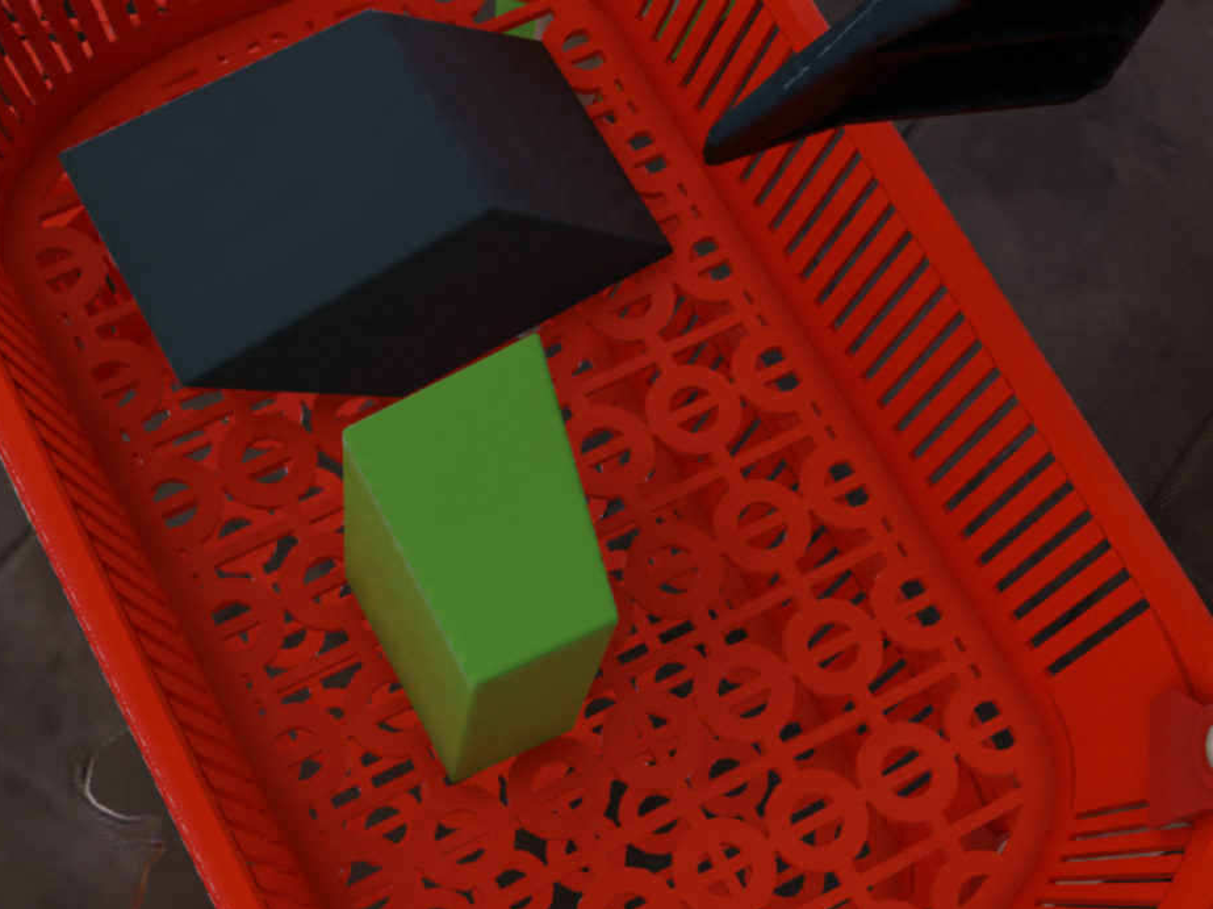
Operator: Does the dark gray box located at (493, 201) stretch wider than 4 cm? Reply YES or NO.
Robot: YES
